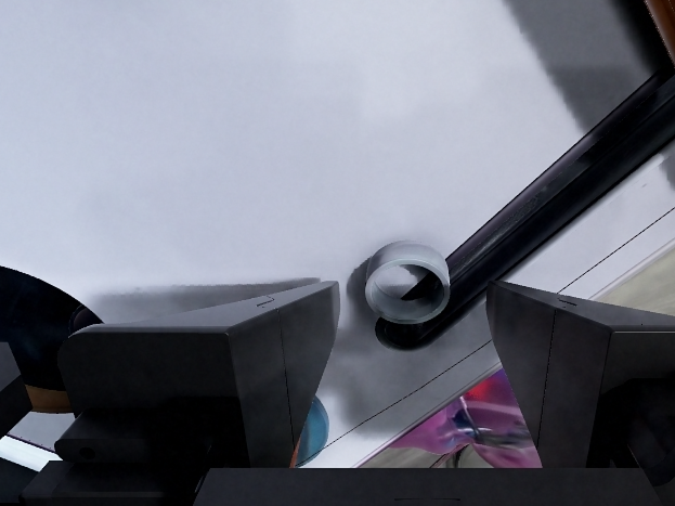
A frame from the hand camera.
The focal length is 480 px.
From fingertips to the surface at (370, 452), what's the distance in centimetres?
11 cm in a straight line.
From fingertips to the surface at (106, 195), what's the distance in centimetres?
10 cm in a straight line.
From fingertips to the surface at (390, 237), what's the distance in centimetres?
2 cm in a straight line.
